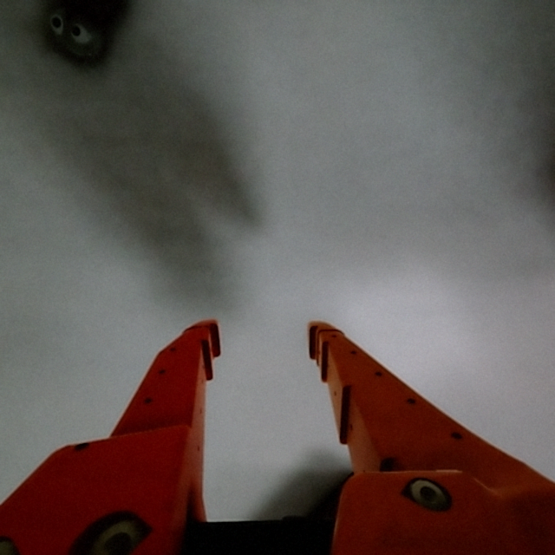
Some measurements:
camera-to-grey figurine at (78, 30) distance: 4.0 inches
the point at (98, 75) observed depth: 4.6 inches
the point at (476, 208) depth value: 5.2 inches
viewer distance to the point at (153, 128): 4.8 inches
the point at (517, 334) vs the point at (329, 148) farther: the point at (517, 334)
